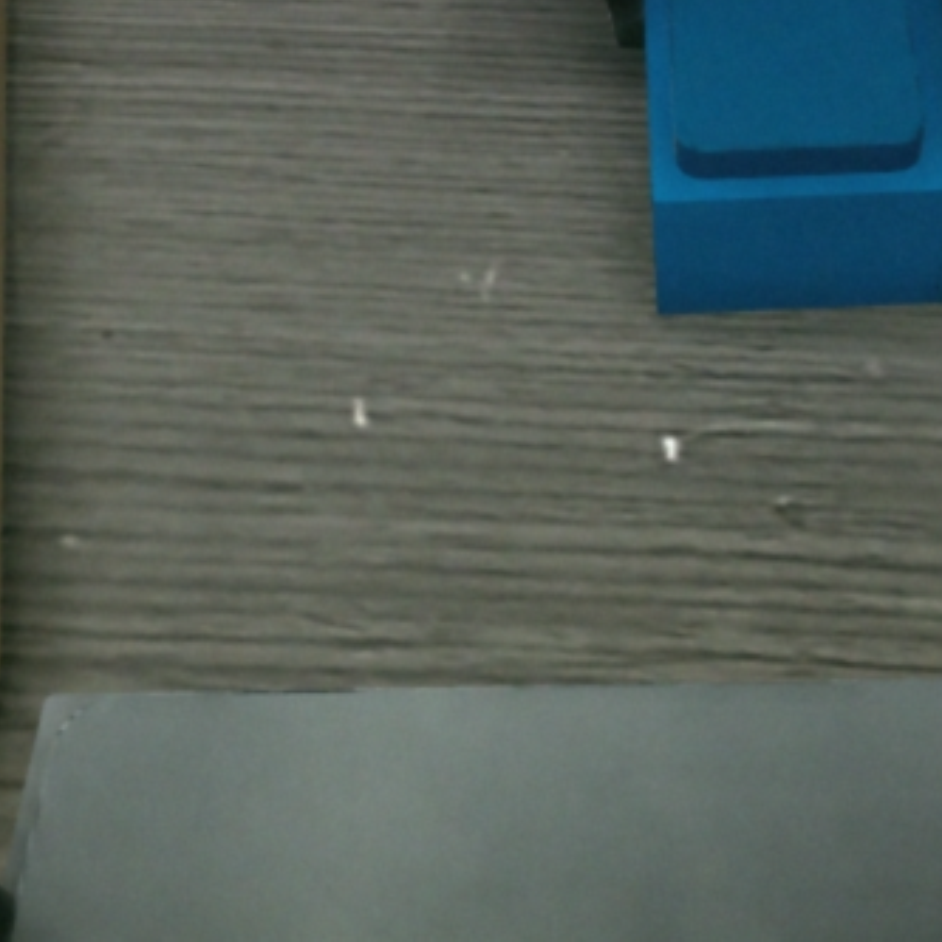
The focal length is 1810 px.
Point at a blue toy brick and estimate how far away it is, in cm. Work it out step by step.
Position in the image: (745, 77)
Opposite edges: (647, 120), (938, 108)
Size in the image = √((938 - 647)² + (120 - 108)²) = 291 px
True size ≈ 3.2 cm
Distance from the camera = focal length · true size / size in the image = 1810 · 3.2 / 291 = 19.9 cm
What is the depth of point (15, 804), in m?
0.17
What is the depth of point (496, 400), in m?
0.20
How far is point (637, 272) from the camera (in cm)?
21.1
